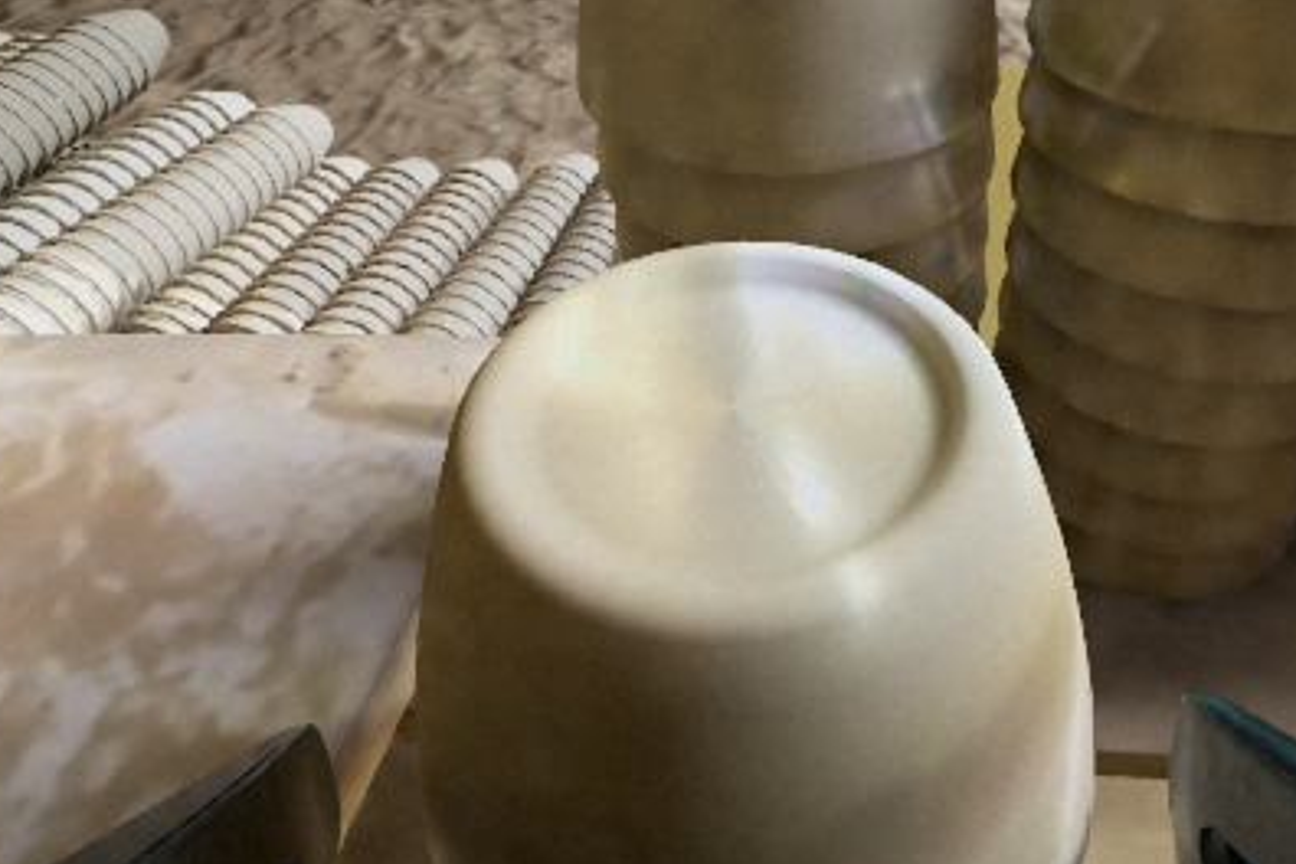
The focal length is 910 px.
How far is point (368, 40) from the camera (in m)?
1.687
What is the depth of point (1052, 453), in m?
0.177
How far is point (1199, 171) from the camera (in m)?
0.129
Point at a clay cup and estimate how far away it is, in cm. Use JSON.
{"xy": [656, 682], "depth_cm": 5.3}
